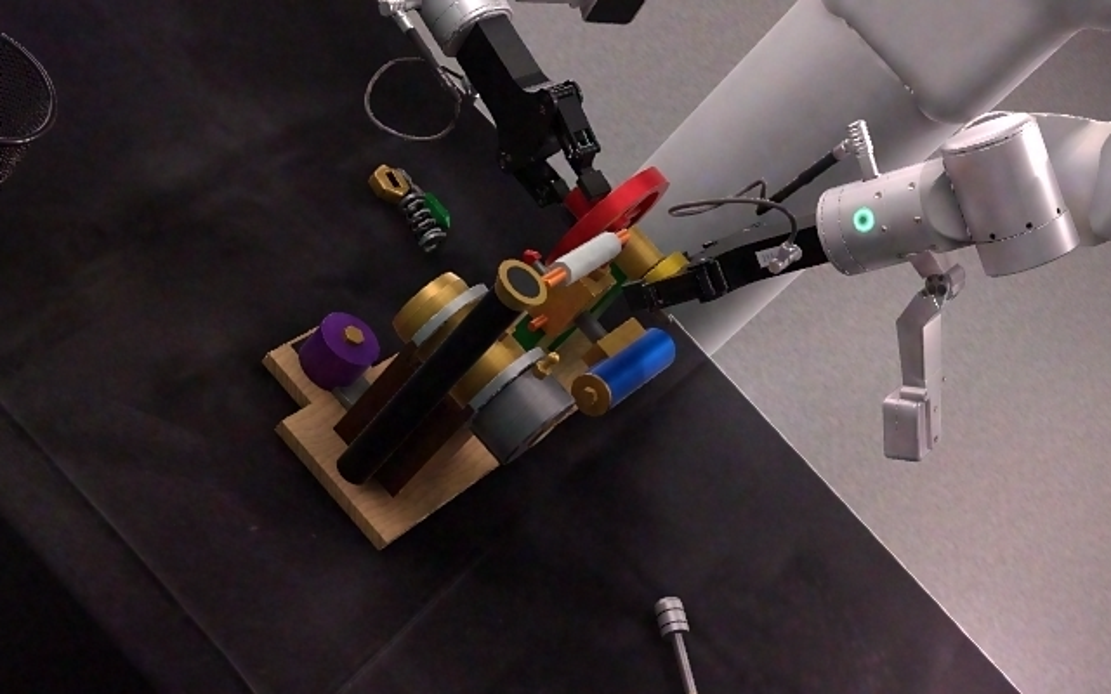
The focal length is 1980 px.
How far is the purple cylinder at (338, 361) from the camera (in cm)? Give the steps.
True size ≈ 4.8 cm
Opposite edges: (319, 386), (367, 326)
Size in pixels = √((367 − 319)² + (386 − 326)²) = 77 px
Depth = focal length × true size ÷ size in pixels = 1980 × 4.8 ÷ 77 = 123.4 cm
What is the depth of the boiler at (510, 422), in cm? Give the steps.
True size ≈ 5.8 cm
Opposite edges: (484, 445), (559, 381)
Size in pixels = √((559 − 484)² + (445 − 381)²) = 99 px
Depth = focal length × true size ÷ size in pixels = 1980 × 5.8 ÷ 99 = 116.0 cm
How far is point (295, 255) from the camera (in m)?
1.293
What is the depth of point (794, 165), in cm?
163.2
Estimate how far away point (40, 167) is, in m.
1.205
